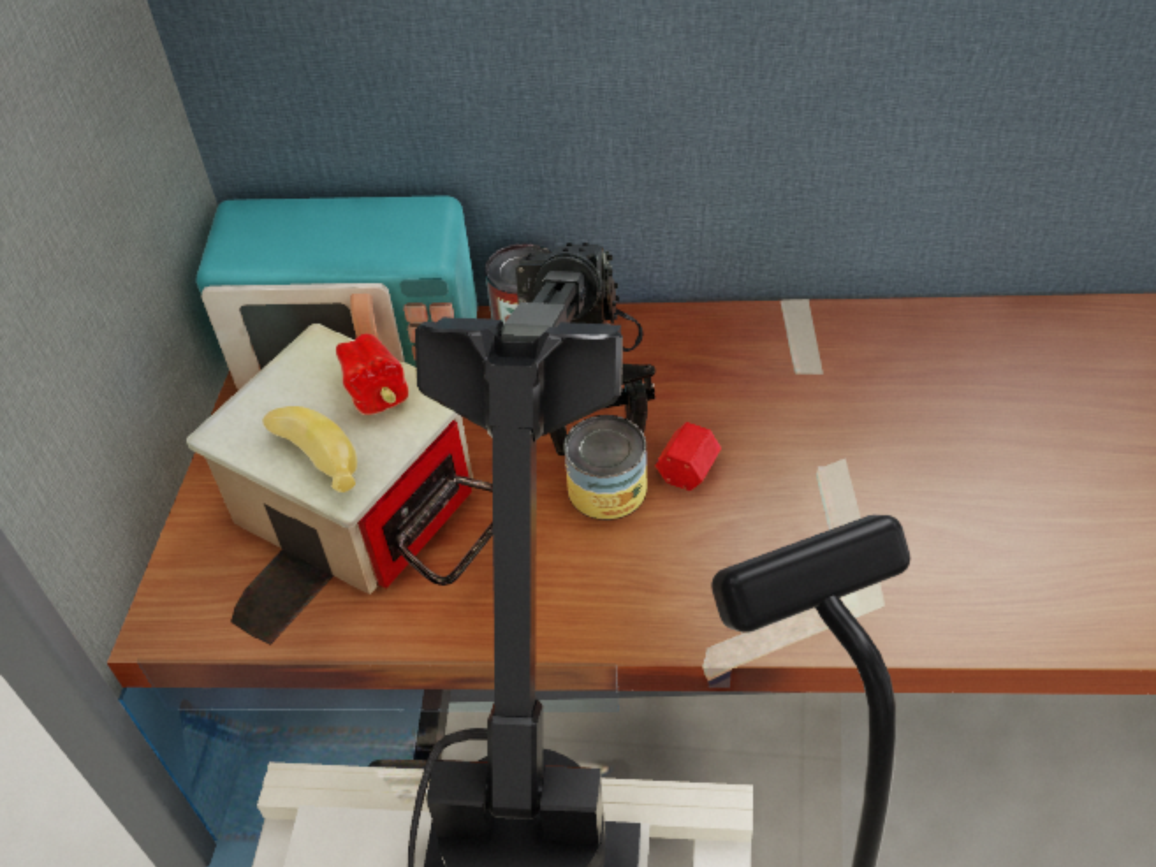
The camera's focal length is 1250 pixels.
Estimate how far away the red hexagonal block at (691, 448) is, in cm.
102.6
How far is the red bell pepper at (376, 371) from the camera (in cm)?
92.2
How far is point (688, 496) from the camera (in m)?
1.040
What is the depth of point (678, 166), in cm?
106.6
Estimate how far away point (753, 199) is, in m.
1.097
